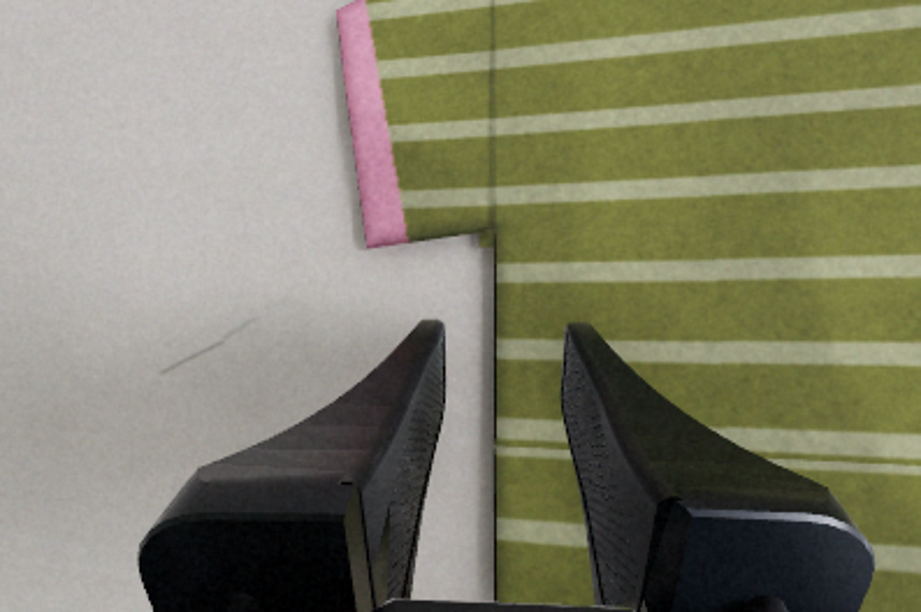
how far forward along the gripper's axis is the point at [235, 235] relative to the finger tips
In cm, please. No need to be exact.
7cm

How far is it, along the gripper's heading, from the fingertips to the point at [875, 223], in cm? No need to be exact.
4cm

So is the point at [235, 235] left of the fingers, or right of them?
left

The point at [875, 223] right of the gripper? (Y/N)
Y

